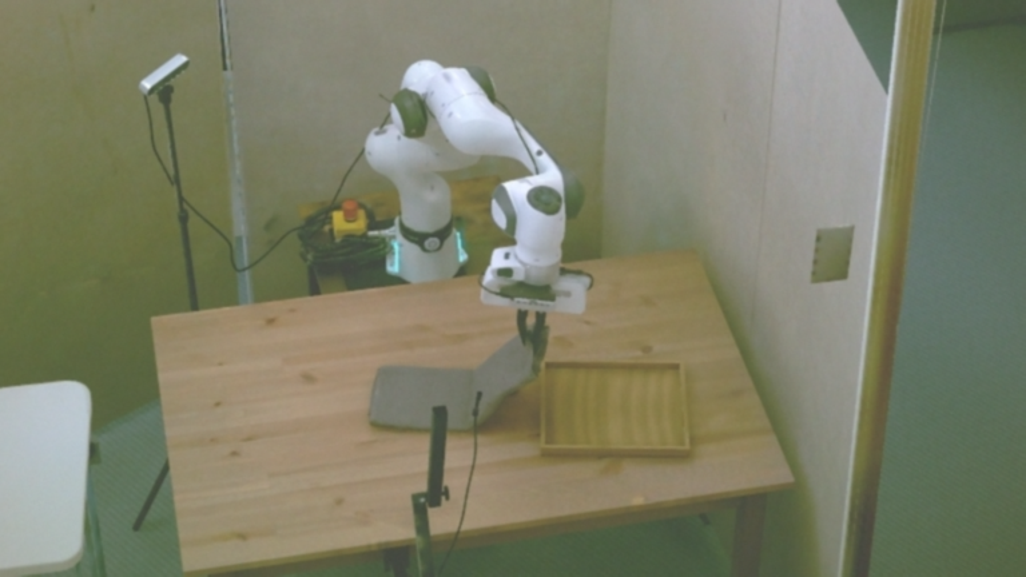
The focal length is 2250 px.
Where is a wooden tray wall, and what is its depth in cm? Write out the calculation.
Position in the image: (579, 363)
Endpoints: (545, 363), (679, 365)
Size in pixels = √((679 - 545)² + (365 - 363)²) = 134 px
Actual size ≈ 27.4 cm
Depth = focal length · actual size / size in pixels = 2250 · 27.4 / 134 = 460.1 cm
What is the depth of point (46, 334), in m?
5.215
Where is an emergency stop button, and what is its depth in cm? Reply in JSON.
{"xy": [352, 221], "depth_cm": 512.1}
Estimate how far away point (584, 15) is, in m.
5.261
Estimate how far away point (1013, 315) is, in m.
5.874
